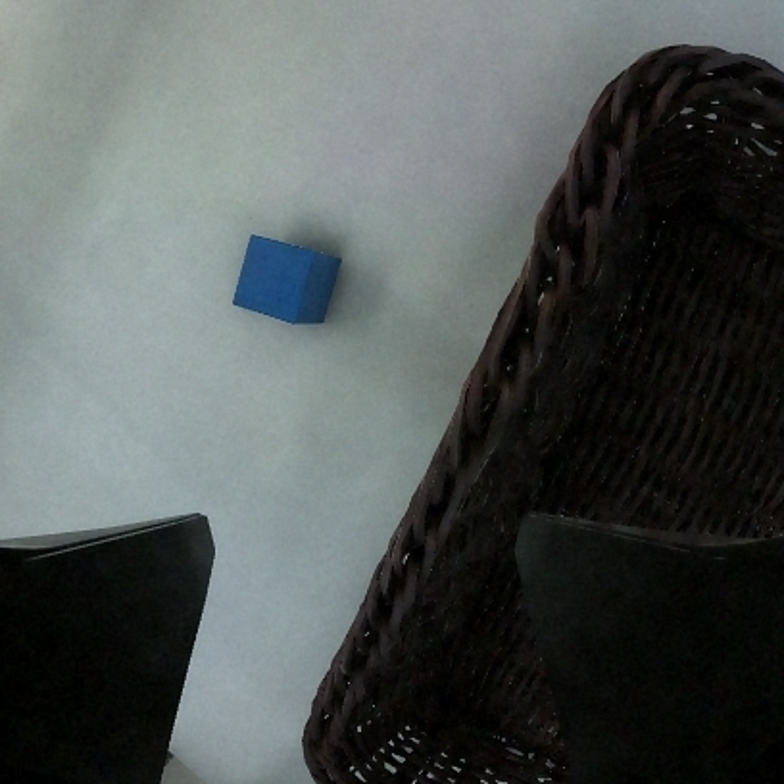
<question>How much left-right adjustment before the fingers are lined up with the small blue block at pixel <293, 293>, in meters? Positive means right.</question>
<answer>-0.026</answer>
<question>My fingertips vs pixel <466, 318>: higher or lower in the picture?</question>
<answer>lower</answer>
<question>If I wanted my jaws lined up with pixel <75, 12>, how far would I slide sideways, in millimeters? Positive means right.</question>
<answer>-167</answer>
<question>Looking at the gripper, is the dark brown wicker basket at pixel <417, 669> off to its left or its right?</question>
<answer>right</answer>
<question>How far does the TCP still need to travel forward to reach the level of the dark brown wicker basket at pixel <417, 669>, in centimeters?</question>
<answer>4.0</answer>
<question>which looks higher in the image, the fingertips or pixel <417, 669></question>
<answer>the fingertips</answer>
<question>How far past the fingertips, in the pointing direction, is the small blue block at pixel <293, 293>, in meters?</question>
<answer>0.125</answer>
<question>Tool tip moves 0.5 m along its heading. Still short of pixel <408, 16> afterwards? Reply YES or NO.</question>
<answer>NO</answer>
